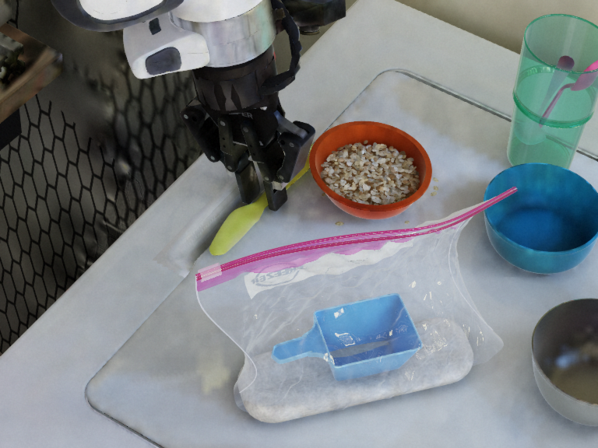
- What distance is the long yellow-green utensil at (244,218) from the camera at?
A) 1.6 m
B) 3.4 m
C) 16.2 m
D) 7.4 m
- A
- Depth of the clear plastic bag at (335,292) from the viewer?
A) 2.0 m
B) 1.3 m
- B
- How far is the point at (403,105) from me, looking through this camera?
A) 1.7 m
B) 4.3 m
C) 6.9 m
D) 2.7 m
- A
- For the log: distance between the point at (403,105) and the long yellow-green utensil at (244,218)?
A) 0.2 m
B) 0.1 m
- A
